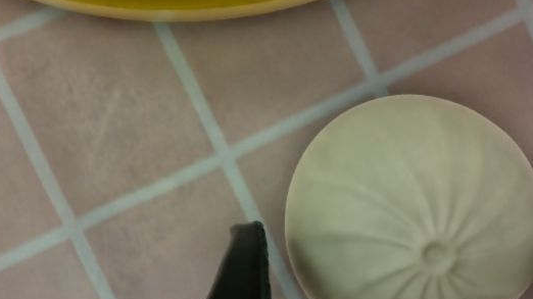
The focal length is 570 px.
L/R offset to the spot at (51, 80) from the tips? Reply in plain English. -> Measured sideways from the fingers, the position of the spot at (51, 80) is 8.0cm left.
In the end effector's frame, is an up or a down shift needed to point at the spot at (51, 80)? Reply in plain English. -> To aim directly at the spot at (51, 80), the end effector must shift, in its own frame, up.
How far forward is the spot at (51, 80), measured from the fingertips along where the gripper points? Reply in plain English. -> Only counting the approach direction, the spot at (51, 80) is forward of the fingertip plane by 2.8cm.
